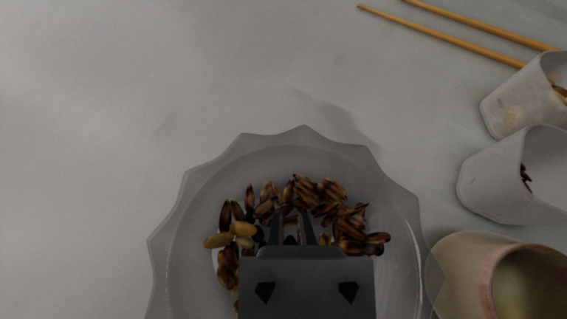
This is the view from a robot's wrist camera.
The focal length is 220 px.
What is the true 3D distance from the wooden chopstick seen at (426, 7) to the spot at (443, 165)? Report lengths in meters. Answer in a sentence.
The actual distance between the wooden chopstick seen at (426, 7) and the spot at (443, 165) is close to 0.211 meters.
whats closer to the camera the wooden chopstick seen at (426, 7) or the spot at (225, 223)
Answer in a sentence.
When the wooden chopstick seen at (426, 7) and the spot at (225, 223) are compared by distance to the camera, the closer is the spot at (225, 223).
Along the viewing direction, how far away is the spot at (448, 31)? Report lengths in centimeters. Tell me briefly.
The spot at (448, 31) sits 26.7 centimeters from the camera.
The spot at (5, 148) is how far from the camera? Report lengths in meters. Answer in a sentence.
From the lens, the spot at (5, 148) is about 0.215 meters away.
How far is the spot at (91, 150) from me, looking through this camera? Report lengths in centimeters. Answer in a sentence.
Measured from the camera, the spot at (91, 150) is 21.4 centimeters away.
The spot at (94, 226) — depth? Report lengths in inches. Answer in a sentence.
From the viewpoint of this photo, the spot at (94, 226) is 7.5 inches away.
